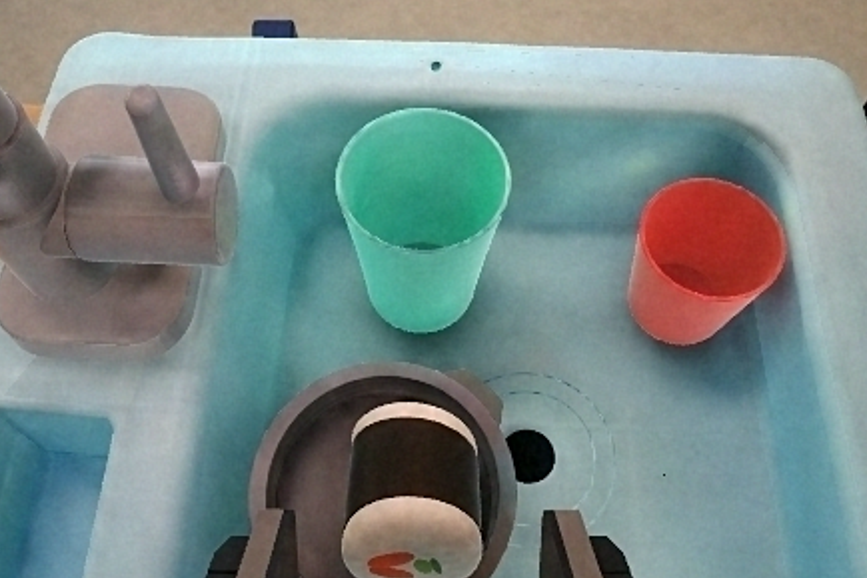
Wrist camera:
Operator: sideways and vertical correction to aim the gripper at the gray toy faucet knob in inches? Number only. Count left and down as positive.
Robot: [2.6, -2.3]
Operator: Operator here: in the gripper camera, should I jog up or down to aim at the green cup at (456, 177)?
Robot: up
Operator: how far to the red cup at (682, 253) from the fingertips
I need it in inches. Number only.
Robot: 6.7
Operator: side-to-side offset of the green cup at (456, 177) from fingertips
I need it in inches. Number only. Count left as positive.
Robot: -0.5
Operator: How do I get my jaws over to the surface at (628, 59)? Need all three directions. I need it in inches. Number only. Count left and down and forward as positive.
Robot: [-2.8, -3.4, 5.8]
